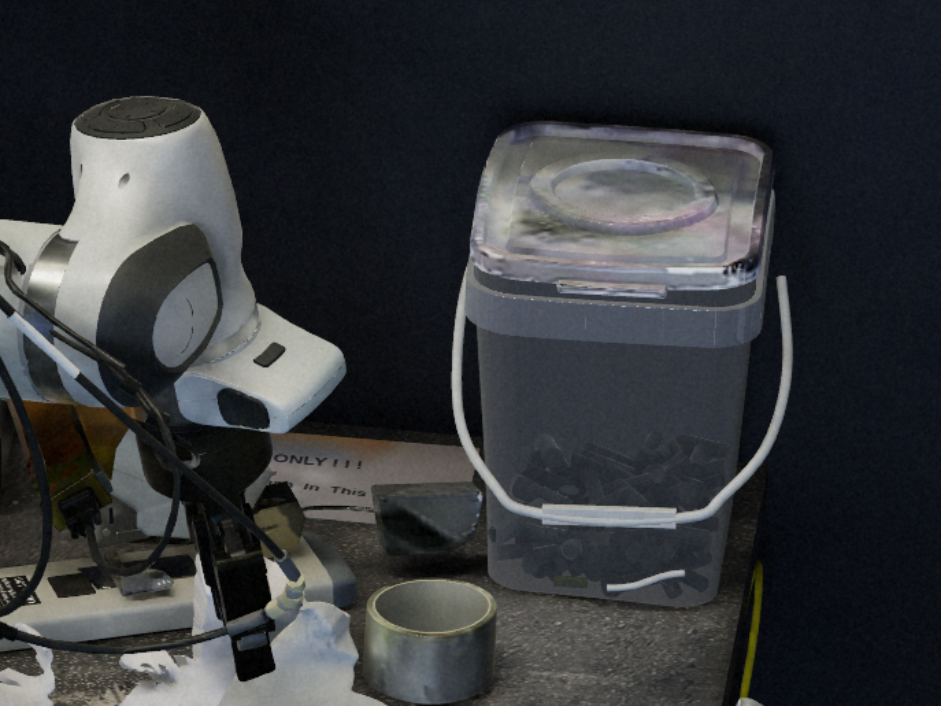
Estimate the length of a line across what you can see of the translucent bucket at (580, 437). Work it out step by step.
True size: about 20.4 cm
Opposite edges: (459, 434), (773, 442)
Apparent size = sqrt((773 - 459)^2 + (442 - 434)^2) = 314 px
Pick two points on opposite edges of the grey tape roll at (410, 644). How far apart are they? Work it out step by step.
True size: about 8.3 cm
Opposite edges: (364, 638), (495, 644)
Apparent size = sqrt((495 - 364)^2 + (644 - 638)^2) = 131 px
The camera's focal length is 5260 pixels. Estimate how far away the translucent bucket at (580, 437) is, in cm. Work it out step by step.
Depth = focal length * true size / apparent size = 5260 * 20.4 / 314 = 341.7 cm
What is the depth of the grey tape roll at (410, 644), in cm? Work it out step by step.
Depth = focal length * true size / apparent size = 5260 * 8.3 / 131 = 333.3 cm
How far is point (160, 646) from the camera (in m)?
2.71
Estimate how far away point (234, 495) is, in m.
2.94
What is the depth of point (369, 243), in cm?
361.8
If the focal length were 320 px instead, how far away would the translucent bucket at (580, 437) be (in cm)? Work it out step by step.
Depth = focal length * true size / apparent size = 320 * 20.4 / 314 = 20.8 cm
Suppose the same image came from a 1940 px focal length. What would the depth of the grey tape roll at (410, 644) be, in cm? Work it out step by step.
Depth = focal length * true size / apparent size = 1940 * 8.3 / 131 = 122.9 cm
